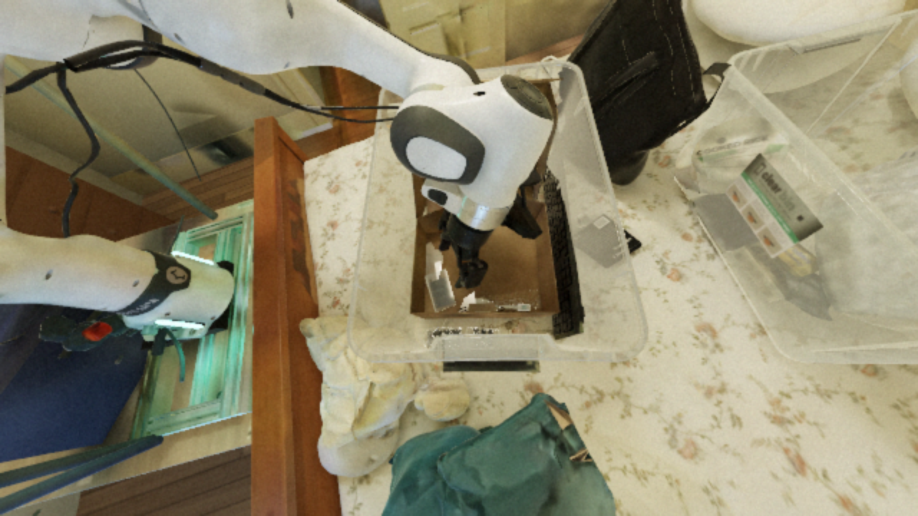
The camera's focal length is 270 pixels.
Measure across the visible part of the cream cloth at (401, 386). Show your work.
Physical size ≈ 26.4 cm
Edges: (323, 398), (461, 378)
Size in pixels = √((461 − 323)² + (398 − 378)²) = 139 px
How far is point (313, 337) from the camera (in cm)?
56.6
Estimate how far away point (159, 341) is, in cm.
58.0
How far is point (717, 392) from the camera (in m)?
0.49
